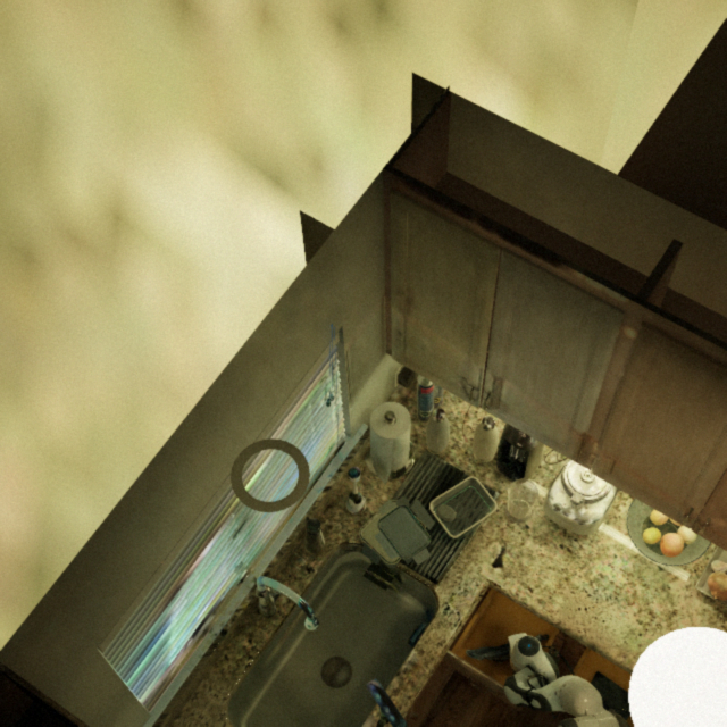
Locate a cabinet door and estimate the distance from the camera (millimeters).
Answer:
(529, 352), 3692 millimeters

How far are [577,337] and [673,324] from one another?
1.176 ft

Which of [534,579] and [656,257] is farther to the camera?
[534,579]

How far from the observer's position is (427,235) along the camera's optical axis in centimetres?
349.5

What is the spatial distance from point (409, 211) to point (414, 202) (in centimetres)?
3.5

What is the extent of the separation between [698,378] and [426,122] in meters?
0.980

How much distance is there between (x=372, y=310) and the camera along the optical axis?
393.0 centimetres

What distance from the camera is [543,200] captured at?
3.642m

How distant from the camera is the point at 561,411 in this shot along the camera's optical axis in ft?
12.707

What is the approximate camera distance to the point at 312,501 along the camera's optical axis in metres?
4.372

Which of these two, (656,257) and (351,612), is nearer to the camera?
(656,257)

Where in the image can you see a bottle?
(437,431)

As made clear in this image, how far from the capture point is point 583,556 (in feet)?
14.660

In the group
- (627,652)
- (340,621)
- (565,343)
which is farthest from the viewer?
(340,621)

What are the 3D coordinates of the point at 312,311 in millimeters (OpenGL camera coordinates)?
(-136, 139, -3472)

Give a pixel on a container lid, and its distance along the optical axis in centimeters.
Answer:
(397, 536), 448.2 centimeters

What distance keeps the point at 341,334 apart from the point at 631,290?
33.30 inches

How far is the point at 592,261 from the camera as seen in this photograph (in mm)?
3663

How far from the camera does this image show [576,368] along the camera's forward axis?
360.6cm

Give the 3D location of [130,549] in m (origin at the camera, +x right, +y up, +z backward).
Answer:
(-0.576, -0.459, -3.187)
